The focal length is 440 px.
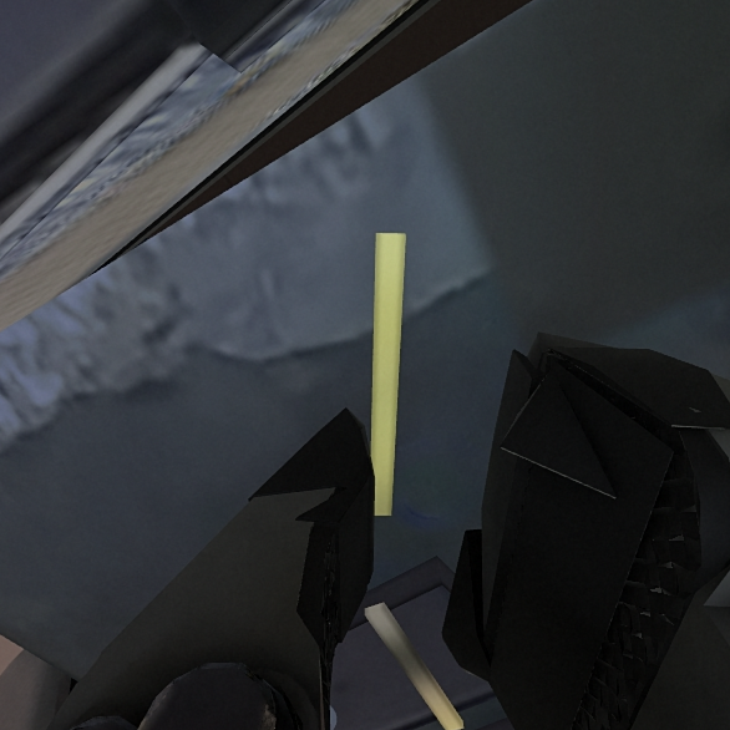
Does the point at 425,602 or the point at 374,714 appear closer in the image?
the point at 425,602

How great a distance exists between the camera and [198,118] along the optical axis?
10.8cm

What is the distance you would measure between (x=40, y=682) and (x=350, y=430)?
26.48 inches

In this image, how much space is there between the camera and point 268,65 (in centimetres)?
10.8

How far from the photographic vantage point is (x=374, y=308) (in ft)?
0.282

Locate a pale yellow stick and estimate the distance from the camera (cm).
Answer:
(383, 350), 8.9 cm

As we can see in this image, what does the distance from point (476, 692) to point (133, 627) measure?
12.4cm

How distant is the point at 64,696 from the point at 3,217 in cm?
62.2

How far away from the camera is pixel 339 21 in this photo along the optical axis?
11.4cm

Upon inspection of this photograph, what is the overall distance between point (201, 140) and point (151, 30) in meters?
0.056

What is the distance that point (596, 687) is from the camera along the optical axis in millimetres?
47

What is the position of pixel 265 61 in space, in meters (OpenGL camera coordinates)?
(-0.023, 0.070, -0.104)

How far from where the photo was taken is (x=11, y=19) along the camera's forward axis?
7.0 centimetres

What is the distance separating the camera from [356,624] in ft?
0.375

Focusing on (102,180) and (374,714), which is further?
(374,714)

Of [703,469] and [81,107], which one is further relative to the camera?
[81,107]

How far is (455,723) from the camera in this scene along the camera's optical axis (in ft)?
0.422

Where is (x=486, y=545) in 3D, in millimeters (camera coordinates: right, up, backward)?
(21, -30, -73)
